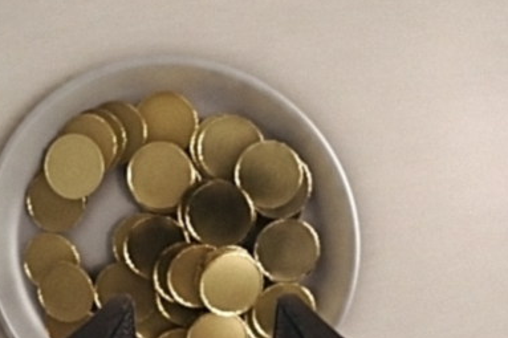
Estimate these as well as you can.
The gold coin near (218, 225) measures 3.4 cm across.
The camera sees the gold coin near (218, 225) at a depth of 20.8 cm.
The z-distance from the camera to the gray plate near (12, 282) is 21.5 cm.
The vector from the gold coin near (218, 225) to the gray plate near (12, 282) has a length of 12.1 cm.
